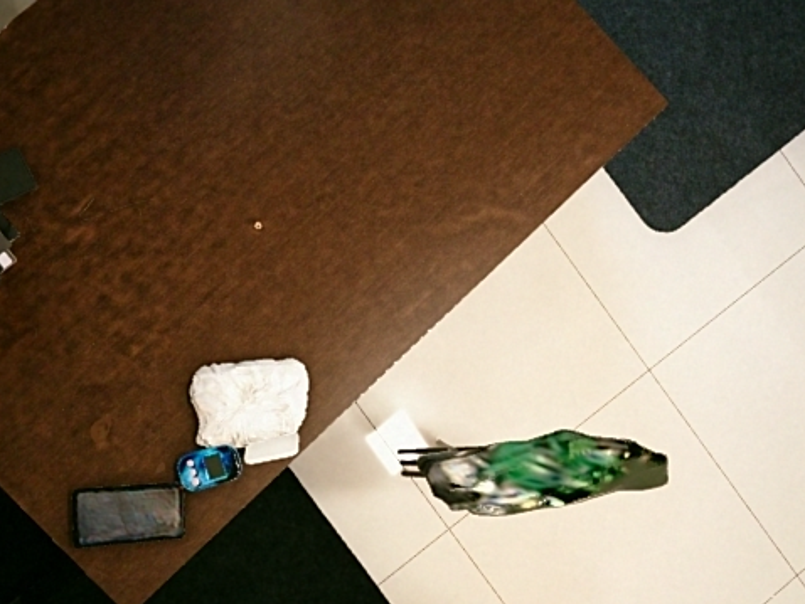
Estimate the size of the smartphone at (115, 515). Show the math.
Real size ≈ 15.0 cm
Endpoints: (72, 518), (185, 511)
Size in pixels = √((185 - 72)² + (518 - 511)²) = 113 px
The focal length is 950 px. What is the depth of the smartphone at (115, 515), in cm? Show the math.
Distance from the camera = focal length · real size / size in pixels = 950 · 15.0 / 113 = 126.1 cm
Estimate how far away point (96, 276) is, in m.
1.320
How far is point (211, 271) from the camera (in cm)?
134.5
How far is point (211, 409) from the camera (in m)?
1.308
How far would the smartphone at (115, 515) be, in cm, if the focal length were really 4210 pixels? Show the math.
Distance from the camera = focal length · real size / size in pixels = 4210 · 15.0 / 113 = 558.8 cm
